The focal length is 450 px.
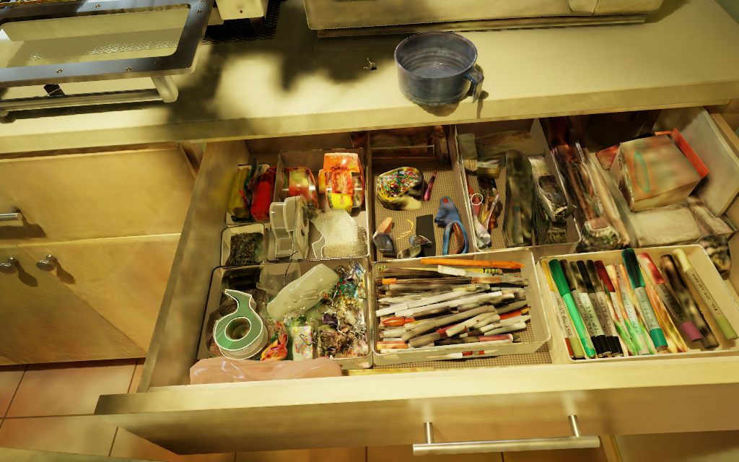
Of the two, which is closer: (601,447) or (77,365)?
(601,447)

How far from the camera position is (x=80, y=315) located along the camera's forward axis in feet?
3.491

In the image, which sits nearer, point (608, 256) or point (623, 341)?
point (623, 341)

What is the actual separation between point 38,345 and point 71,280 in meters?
0.410

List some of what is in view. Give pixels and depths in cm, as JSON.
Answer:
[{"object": "round container", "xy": [441, 73], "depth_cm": 63.2}, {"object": "clear tape roll", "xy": [277, 208], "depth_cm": 67.6}]

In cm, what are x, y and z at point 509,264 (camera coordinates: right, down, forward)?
(20.1, 4.8, 64.3)

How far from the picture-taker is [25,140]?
2.074 ft

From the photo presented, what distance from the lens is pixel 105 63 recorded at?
585mm

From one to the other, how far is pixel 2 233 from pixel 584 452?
139.8 cm

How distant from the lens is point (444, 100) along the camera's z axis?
1.914 ft

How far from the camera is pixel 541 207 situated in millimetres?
691

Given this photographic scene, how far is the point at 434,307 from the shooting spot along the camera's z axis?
60.4 centimetres

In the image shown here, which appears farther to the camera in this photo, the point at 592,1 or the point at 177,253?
the point at 592,1

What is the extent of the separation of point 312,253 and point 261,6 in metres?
0.393

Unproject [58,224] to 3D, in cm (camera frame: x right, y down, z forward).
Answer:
(-55.0, -1.2, 78.8)

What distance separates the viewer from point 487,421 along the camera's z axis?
49.7 cm

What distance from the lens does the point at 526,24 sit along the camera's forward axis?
682 millimetres

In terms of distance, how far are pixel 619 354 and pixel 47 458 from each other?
690mm
